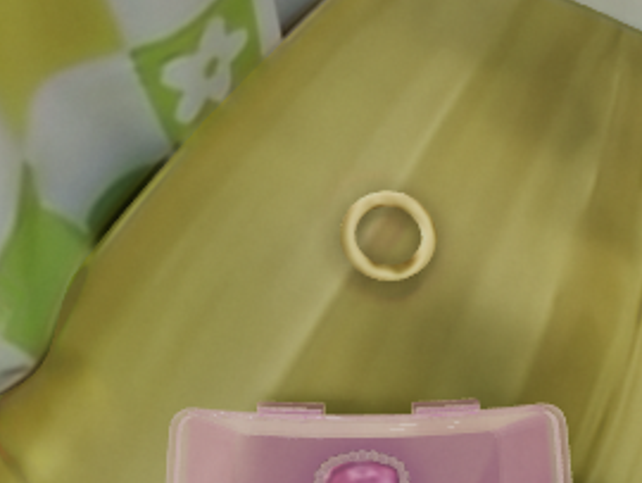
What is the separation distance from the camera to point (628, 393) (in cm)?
15.5

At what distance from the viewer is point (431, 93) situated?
0.751ft

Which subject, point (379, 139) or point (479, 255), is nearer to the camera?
point (479, 255)

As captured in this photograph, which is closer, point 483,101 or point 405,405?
point 405,405

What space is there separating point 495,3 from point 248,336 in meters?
0.25

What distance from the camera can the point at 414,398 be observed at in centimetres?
16.5

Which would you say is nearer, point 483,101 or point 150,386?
point 150,386

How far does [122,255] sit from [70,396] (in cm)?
6.5

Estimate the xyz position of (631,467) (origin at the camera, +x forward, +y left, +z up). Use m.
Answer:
(0.142, -0.115, -0.090)

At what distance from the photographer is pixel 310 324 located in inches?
7.11

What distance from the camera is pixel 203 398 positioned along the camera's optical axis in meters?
0.17

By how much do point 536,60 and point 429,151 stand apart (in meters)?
0.10

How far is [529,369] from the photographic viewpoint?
16.5 centimetres

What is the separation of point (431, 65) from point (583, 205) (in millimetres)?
109

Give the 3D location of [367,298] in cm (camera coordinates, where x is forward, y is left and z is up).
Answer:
(18.4, -1.8, -2.2)

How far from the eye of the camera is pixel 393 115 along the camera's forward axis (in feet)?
0.73

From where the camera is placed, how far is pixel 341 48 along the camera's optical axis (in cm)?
24.8
